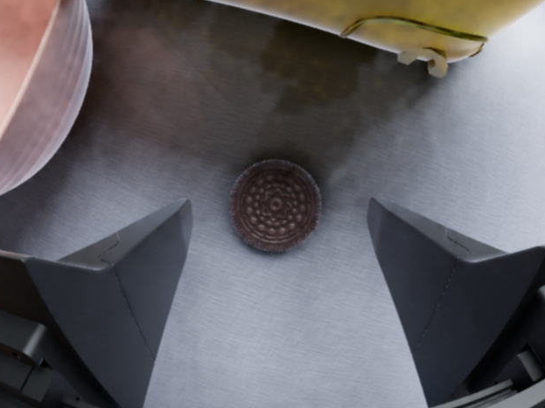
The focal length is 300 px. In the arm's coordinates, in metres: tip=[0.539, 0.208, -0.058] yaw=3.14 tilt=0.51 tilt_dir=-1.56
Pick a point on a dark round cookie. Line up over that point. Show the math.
Dark round cookie: at (280, 215)
Where the gripper would land: (278, 211)
Error right in the picture ≈ 0.000 m
Error up in the picture ≈ -0.002 m
Picture right, in the arm's axes = (cos(yaw), sin(yaw)) = (cos(3.14), sin(3.14)) = (-1.000, 0.002)
Picture up, in the arm's axes = (-sin(yaw), cos(yaw)) = (-0.002, -1.000)
Move = error right * picture right + error up * picture up = 0.000 * (-1.000, 0.002) + (-0.002) * (-0.002, -1.000) = (0.000, 0.002) m
New position = tip + move = (0.539, 0.208) + (0.000, 0.002) = (0.539, 0.210) m
Length of the move = sqrt(0.000^2 + 0.002^2) = 0.002 m
Already lined up (within 0.02 m)? 0.002 < 0.02, so yes
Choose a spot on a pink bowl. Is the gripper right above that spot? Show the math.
Pink bowl: at (7, 84)
Where the gripper would land: (278, 211)
Error right in the picture ≈ -0.188 m
Error up in the picture ≈ 0.084 m
Picture right, in the arm's axes = (cos(yaw), sin(yaw)) = (cos(3.14), sin(3.14)) = (-1.000, 0.002)
Picture up, in the arm's axes = (-sin(yaw), cos(yaw)) = (-0.002, -1.000)
Move = error right * picture right + error up * picture up = -0.188 * (-1.000, 0.002) + 0.084 * (-0.002, -1.000) = (0.188, -0.084) m
New position = tip + move = (0.539, 0.208) + (0.188, -0.084) = (0.727, 0.124) m
Length of the move = sqrt(0.188^2 + (-0.084)^2) = 0.206 m
Lined up (within 0.02 m)? 0.206 >= 0.02, so no
